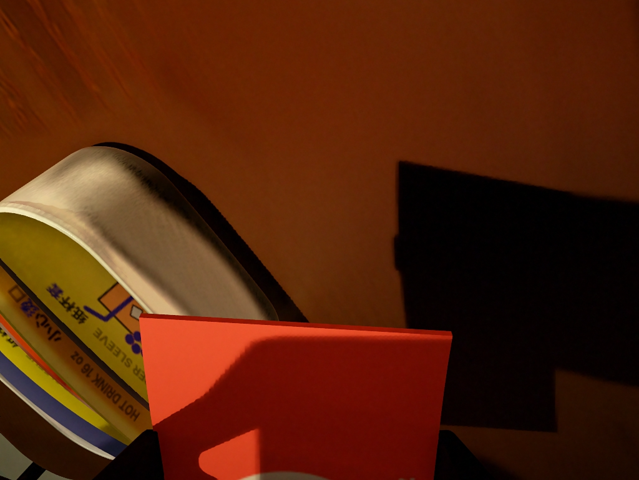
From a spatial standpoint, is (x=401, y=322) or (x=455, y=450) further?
(x=401, y=322)

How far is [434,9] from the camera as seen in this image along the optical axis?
0.164m

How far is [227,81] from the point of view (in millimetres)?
201

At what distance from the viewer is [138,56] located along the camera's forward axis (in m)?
0.207

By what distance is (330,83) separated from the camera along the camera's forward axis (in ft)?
0.617

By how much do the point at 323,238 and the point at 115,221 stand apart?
0.073 meters

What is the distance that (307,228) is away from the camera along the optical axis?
0.228 metres

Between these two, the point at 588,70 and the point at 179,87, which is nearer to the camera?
the point at 588,70

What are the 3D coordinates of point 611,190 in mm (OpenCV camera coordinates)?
(84, -14, 177)

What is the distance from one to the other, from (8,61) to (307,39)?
0.122m

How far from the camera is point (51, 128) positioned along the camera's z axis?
0.798 feet

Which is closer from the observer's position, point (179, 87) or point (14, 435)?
point (179, 87)

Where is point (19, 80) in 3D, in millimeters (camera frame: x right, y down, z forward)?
(-113, -60, 233)

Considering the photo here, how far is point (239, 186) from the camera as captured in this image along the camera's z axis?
0.227m

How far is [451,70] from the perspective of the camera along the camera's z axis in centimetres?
17.2

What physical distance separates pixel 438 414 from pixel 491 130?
9.0 cm

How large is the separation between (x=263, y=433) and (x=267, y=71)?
11.4 cm

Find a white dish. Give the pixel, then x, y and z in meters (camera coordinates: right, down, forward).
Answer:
(133,204), at (-0.064, -0.012, 0.214)
